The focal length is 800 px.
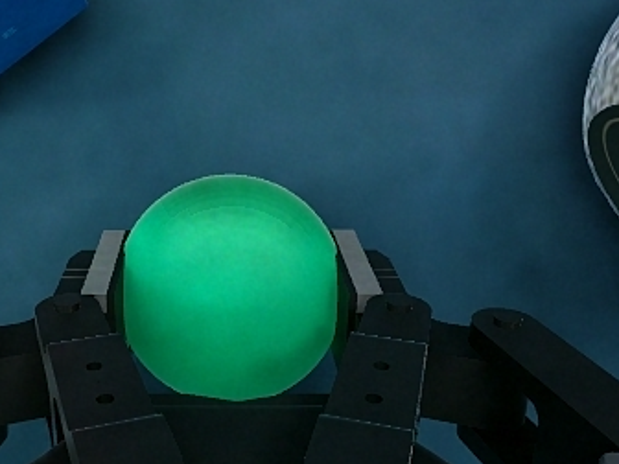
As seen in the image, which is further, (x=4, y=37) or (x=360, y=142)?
(x=360, y=142)

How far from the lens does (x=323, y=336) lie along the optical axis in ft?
0.56

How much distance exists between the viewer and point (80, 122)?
0.21 metres

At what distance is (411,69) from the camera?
22.1cm

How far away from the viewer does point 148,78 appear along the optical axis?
8.39 inches

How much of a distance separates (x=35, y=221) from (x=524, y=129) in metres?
0.14

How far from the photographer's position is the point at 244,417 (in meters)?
0.12

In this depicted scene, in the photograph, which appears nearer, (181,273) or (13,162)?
(181,273)

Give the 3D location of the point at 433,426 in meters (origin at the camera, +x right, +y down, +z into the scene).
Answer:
(0.034, 0.054, 0.226)

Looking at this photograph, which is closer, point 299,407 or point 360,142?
point 299,407

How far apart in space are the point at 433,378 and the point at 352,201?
0.08m

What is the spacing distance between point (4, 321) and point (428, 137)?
12.7cm

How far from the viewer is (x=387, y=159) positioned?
0.22m

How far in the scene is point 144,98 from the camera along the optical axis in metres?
0.21

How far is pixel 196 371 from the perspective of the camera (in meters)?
0.16

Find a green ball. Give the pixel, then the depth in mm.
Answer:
(196,277), 156 mm

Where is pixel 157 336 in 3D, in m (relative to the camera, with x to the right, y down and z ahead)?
(-0.031, 0.021, 0.160)

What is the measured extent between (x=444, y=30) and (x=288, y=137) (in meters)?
0.05
